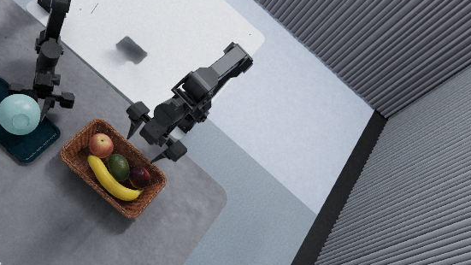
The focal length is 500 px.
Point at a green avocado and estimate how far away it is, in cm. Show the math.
Position in the image: (117, 162)
Opposite edges: (114, 153), (123, 181)
Size in the image = sqrt((123 - 114)**2 + (181 - 153)**2) = 29 px
Actual size ~ 8.7 cm
Distance from the camera = focal length * actual size / size in the image = 500 * 8.7 / 29 = 150.0 cm
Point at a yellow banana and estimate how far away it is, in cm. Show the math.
Position in the image: (111, 186)
Opposite edges: (90, 166), (136, 197)
Size in the image = sqrt((136 - 90)**2 + (197 - 166)**2) = 55 px
Actual size ~ 16.7 cm
Distance from the camera = focal length * actual size / size in the image = 500 * 16.7 / 55 = 151.8 cm
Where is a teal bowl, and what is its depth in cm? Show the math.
Position in the image: (24, 117)
Opposite edges: (19, 94), (19, 135)
Size in the image = 135 - 94 = 41 px
Actual size ~ 11.4 cm
Distance from the camera = focal length * actual size / size in the image = 500 * 11.4 / 41 = 139.0 cm
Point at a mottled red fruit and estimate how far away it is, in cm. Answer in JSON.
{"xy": [102, 146], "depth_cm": 148.3}
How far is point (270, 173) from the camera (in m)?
2.823
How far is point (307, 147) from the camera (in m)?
3.019
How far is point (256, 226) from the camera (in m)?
2.638
